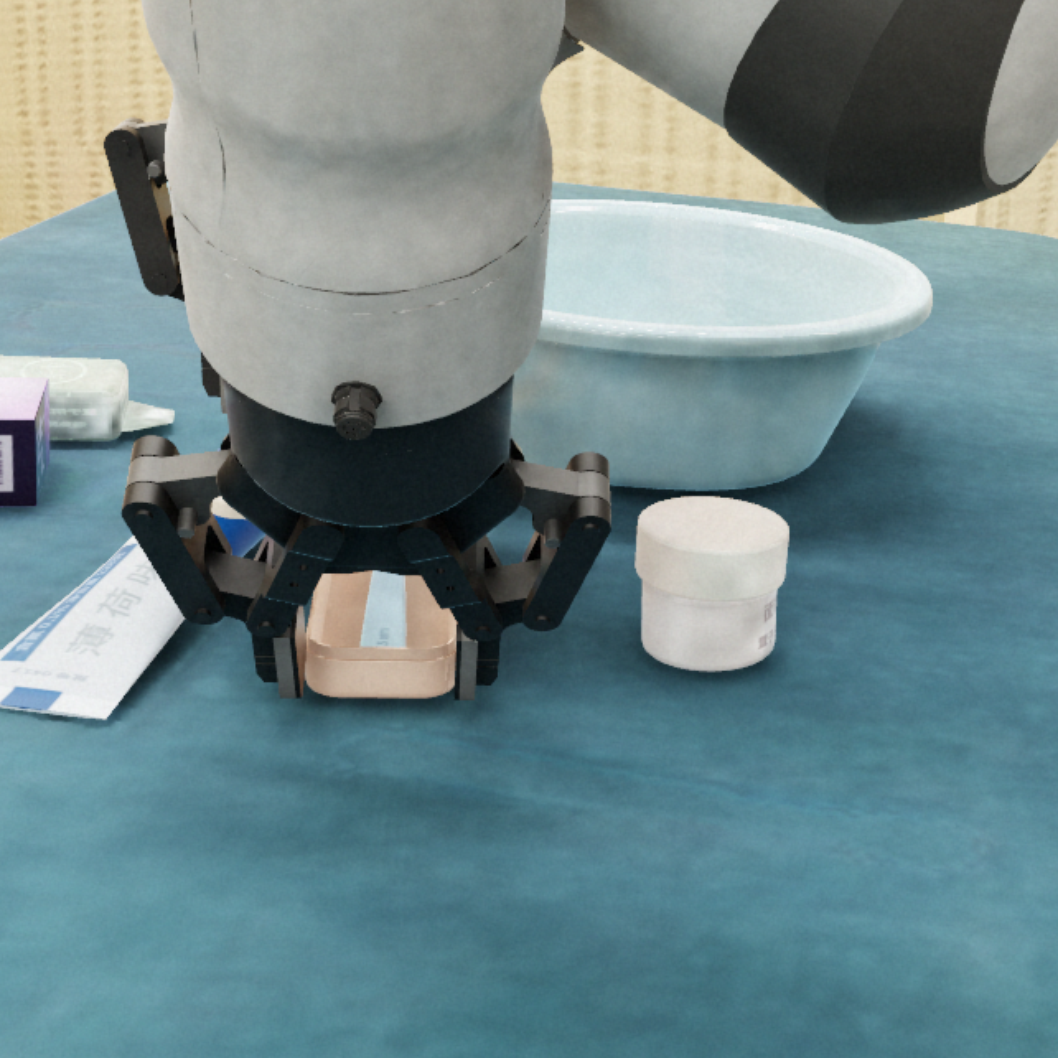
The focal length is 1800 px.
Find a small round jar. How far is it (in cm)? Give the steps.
Pixel: (699, 643)
Endpoints: (641, 623), (776, 632)
Apparent size = sqrt((776 - 641)**2 + (632 - 623)**2) = 135 px
Real size ~ 4.8 cm
Depth = focal length * real size / apparent size = 1800 * 4.8 / 135 = 64.0 cm
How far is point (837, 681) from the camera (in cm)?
63.8
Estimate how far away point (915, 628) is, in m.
0.686
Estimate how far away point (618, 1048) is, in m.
0.438
